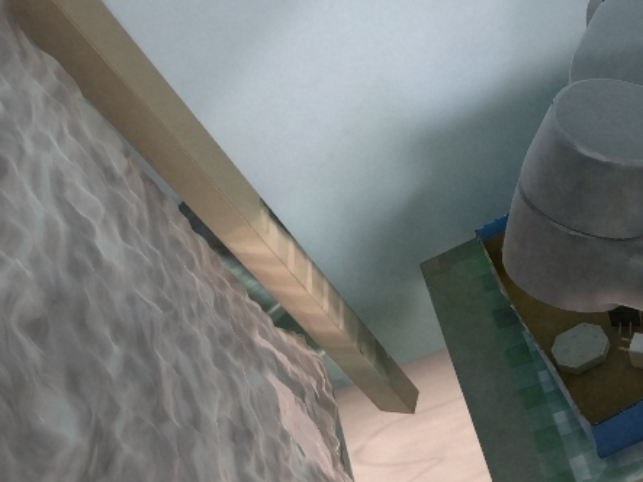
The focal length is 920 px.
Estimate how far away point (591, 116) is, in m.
0.520
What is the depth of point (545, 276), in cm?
54.7
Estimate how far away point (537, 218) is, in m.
0.532
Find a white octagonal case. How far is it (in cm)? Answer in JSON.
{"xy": [572, 357], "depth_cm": 115.4}
